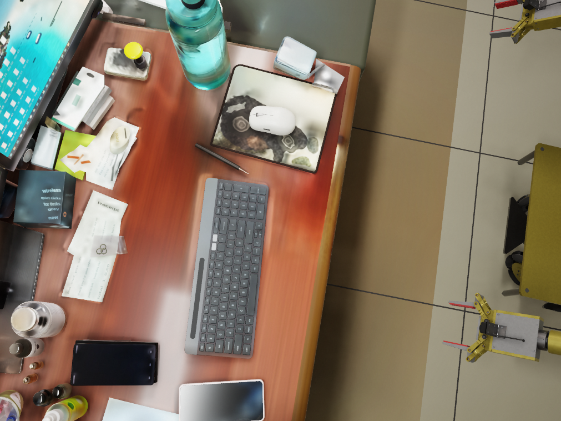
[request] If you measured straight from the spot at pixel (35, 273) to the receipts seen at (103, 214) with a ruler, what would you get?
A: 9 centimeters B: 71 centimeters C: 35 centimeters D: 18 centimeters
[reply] D
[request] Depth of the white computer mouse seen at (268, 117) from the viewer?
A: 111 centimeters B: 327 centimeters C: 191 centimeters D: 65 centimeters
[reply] A
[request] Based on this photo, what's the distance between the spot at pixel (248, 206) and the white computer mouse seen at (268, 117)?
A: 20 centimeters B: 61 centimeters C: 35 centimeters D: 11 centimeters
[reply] A
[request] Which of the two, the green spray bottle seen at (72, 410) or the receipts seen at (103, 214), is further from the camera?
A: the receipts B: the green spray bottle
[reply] A
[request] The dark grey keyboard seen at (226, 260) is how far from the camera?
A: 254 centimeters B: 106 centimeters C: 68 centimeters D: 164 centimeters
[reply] B
